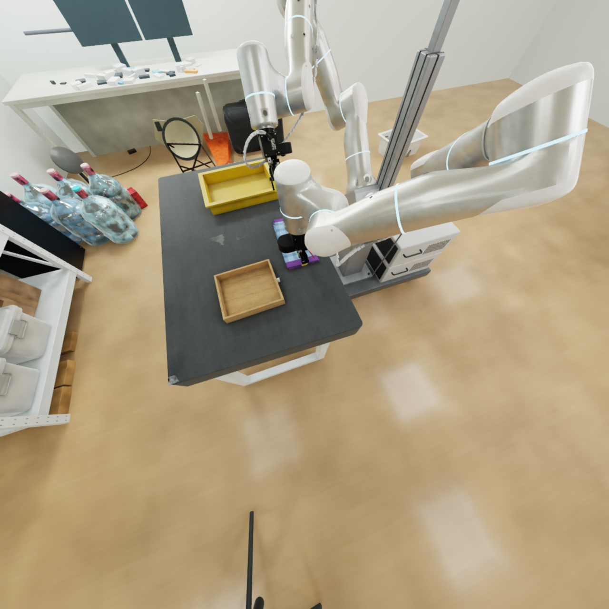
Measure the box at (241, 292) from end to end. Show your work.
Real size ≈ 24.8 cm
Edges: (218, 299), (280, 281)
Apparent size = √((280 − 218)² + (299 − 281)²) = 65 px
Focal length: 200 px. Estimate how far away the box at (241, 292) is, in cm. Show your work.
Distance = focal length × real size / apparent size = 200 × 24.8 / 65 = 76.3 cm
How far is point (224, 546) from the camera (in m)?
1.030
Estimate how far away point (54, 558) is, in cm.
101.6
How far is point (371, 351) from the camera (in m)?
1.466
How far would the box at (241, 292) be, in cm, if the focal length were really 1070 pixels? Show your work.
Distance = focal length × real size / apparent size = 1070 × 24.8 / 65 = 408.2 cm
